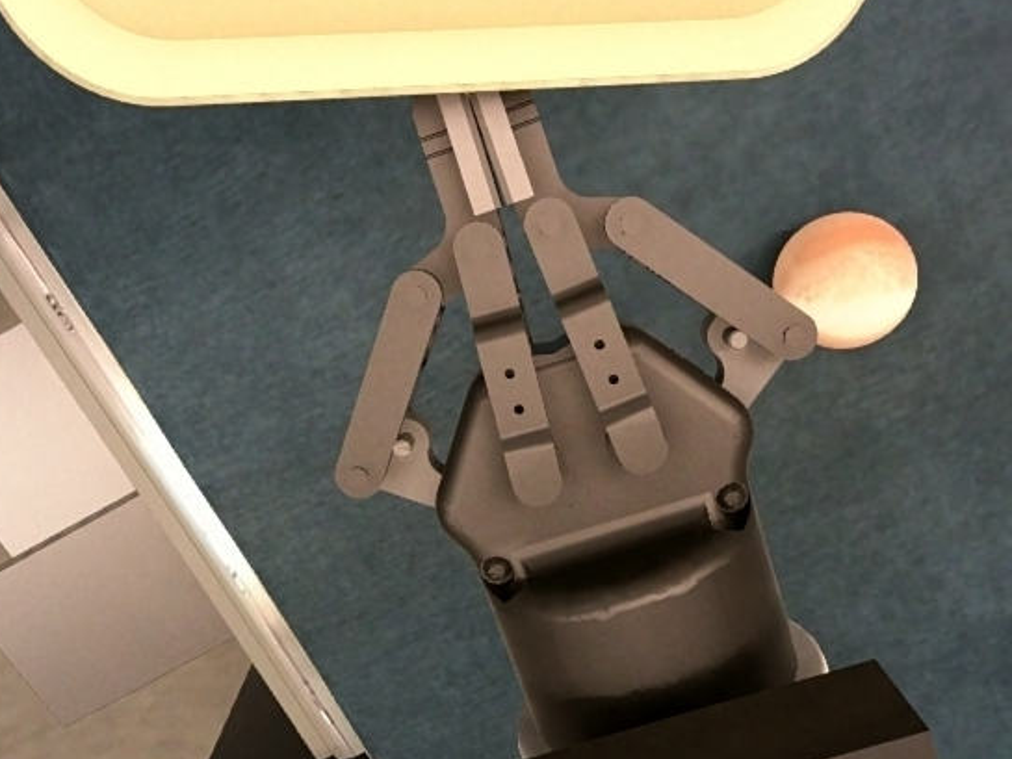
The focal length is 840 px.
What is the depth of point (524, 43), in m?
0.180
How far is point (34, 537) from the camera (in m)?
1.026
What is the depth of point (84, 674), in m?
0.488
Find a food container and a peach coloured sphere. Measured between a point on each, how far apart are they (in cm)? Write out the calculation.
Food container: at (619, 82), depth ≈ 18.6 cm
Peach coloured sphere: at (827, 271), depth ≈ 37.5 cm
Gap in the image plane ≈ 11.5 cm
Depth gap = 37.5 - 18.6 = 18.9 cm
Total distance = √(gap in the image plane² + depth gap²) = √(11.5² + 18.9²) = 22.1 cm
